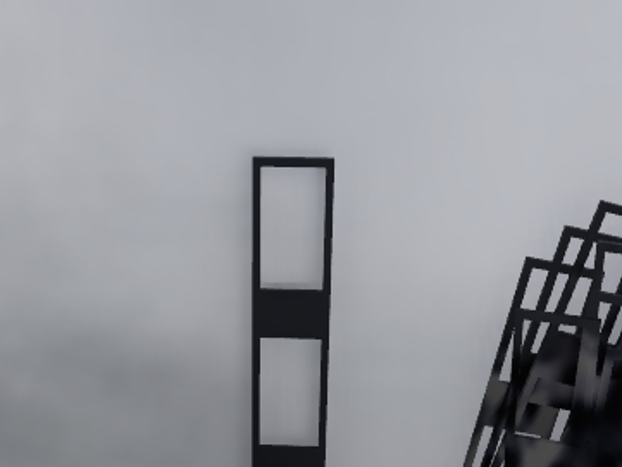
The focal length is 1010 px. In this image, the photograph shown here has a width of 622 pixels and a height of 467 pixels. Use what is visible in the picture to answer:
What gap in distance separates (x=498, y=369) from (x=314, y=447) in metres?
0.025

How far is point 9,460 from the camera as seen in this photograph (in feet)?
0.434

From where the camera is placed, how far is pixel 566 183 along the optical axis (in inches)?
4.64

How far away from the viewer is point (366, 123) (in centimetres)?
11.5

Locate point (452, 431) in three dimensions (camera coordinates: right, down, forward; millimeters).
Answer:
(18, 25, 130)

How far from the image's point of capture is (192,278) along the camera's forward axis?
4.82 inches

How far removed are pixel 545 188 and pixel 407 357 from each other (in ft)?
0.088

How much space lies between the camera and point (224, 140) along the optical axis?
0.116 meters

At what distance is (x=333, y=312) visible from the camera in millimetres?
124

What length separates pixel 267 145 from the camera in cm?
11.6

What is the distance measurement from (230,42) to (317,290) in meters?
0.031

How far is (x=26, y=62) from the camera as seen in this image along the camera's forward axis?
11.3cm

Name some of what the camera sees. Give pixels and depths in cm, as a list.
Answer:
- black window strip (292, 462): 13.0 cm

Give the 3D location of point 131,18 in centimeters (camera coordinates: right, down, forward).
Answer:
(-2.0, -2.4, 11.1)
